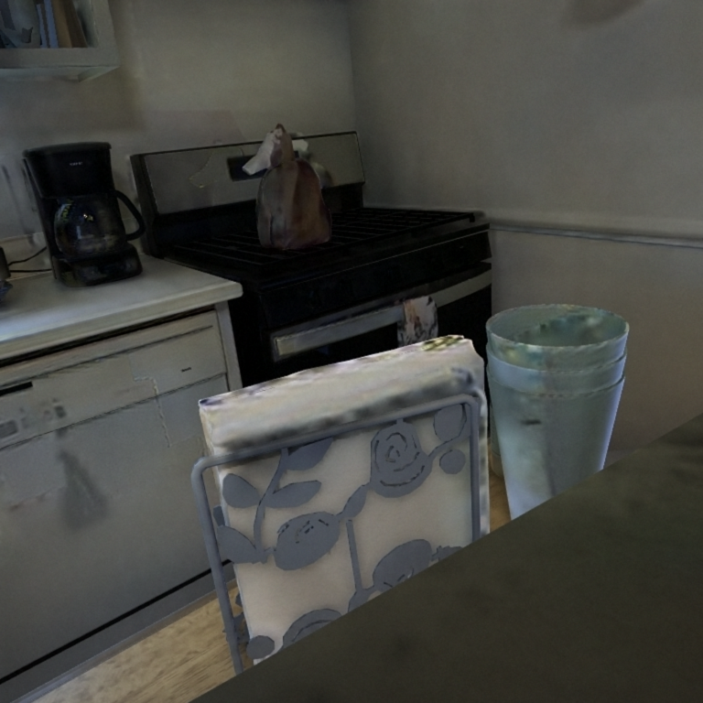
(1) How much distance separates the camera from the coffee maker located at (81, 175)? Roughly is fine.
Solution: about 4ft
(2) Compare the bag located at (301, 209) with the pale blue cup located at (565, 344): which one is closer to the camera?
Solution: the pale blue cup
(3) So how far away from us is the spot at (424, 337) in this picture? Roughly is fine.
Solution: about 5ft
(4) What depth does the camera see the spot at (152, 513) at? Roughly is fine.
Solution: about 4ft
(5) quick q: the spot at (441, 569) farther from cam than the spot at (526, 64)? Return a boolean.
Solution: false
